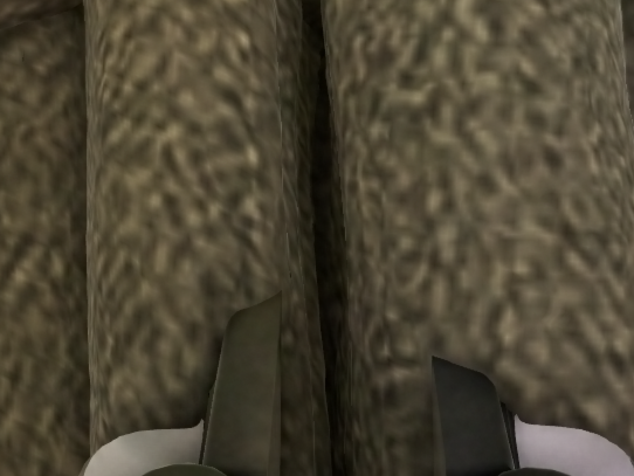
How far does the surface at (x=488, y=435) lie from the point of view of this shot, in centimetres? Depth: 9.9 centimetres.
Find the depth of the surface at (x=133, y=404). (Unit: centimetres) Around 12.0 centimetres.
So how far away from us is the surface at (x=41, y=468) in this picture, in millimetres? Its depth is about 147 millimetres.
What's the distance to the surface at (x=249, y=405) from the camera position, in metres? 0.104 metres or so.
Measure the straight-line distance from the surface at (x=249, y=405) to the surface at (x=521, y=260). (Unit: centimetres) The distance is about 3.3 centimetres.
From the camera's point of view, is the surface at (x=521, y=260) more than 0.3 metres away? no
